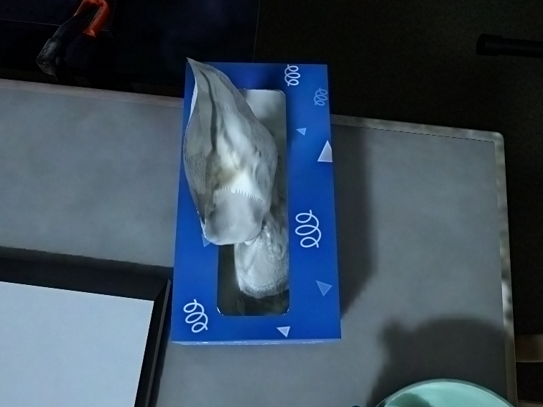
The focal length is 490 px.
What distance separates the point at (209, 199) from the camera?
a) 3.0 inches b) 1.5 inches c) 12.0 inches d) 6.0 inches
c
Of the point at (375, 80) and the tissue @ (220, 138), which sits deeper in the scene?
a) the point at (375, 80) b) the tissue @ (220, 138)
a
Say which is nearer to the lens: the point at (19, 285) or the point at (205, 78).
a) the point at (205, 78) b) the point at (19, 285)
a
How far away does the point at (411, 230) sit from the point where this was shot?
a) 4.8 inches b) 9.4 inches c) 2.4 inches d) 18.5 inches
d
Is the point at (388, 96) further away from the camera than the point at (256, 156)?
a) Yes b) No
a
